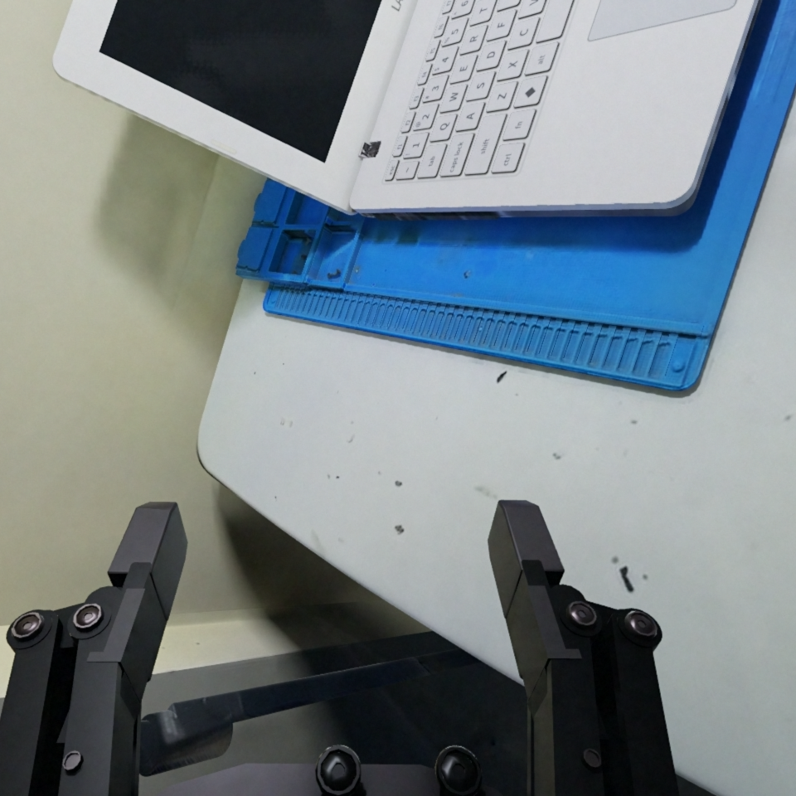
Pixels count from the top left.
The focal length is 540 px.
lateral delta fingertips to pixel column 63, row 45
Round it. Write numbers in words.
Six inches to the left.
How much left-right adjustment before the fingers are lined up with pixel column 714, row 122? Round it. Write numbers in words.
Six inches to the right.
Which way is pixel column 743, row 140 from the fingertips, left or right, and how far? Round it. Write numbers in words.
Seven inches to the right.
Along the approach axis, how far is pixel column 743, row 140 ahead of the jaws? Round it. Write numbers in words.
Seven inches.
